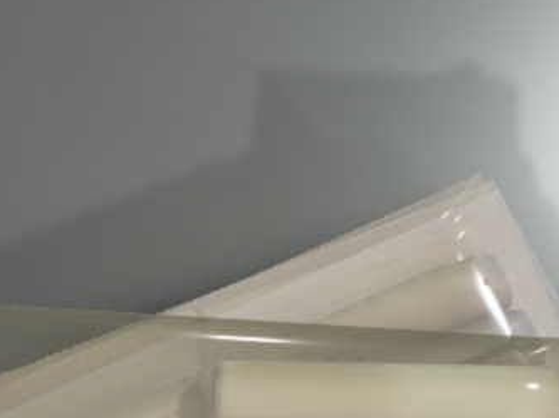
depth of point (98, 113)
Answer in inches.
11.8 in

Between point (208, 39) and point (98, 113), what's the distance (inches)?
1.5 in

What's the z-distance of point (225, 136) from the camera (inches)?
11.7 in

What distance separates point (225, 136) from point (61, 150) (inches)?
1.9 in

